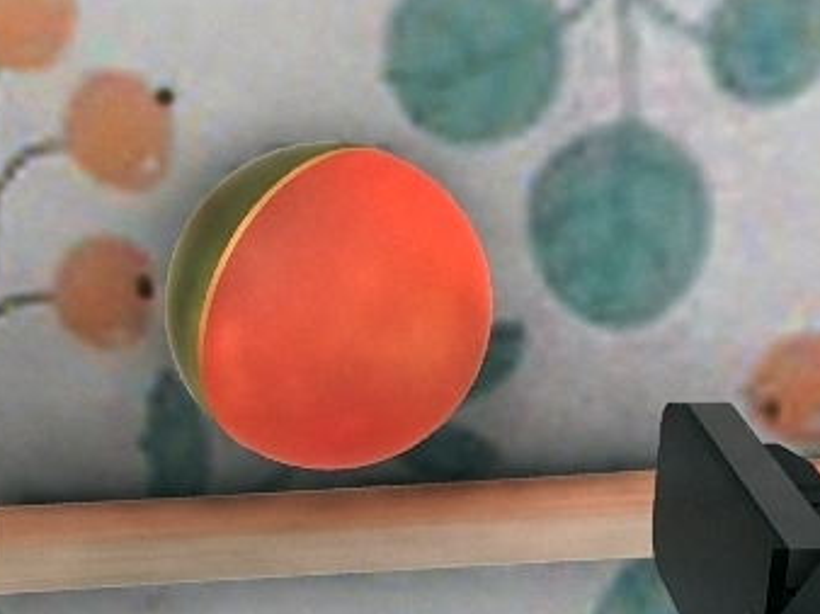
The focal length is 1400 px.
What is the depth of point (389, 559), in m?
0.244
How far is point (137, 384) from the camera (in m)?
0.252
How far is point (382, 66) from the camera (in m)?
0.231
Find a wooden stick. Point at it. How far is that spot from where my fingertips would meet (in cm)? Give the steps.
Where the fingertips would meet: pixel (319, 458), depth ≈ 17.1 cm
Wooden stick: pixel (522, 527), depth ≈ 24.0 cm
Ahead = object depth - fingertip depth = 24.0 - 17.1 = 6.9 cm
Right of the fingertips ≈ 3.7 cm
Down from the fingertips ≈ 2.2 cm
Total distance = √(ahead² + right² + down²) = √(6.9² + 3.7² + 2.2²) = 8.1 cm
